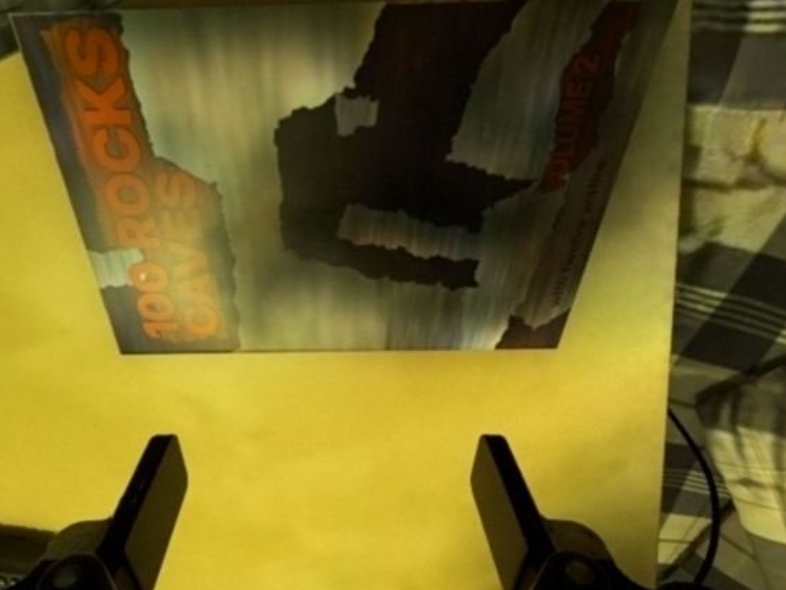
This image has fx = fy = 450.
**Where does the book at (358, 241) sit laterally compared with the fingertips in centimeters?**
Right 0.9 cm.

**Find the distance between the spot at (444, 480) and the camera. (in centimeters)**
Approx. 25.3 cm.

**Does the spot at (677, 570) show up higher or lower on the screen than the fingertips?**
Lower.

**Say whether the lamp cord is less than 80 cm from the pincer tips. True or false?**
True.

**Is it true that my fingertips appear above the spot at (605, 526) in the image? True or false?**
True.

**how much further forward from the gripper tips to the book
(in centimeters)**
Approx. 3.9 cm.

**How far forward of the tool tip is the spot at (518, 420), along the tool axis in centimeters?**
Approx. 6.5 cm.

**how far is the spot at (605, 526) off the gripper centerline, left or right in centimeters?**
Right 16.3 cm.

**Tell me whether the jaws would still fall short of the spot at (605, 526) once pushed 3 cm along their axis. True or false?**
True.

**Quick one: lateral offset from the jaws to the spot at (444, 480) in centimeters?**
Right 6.2 cm.

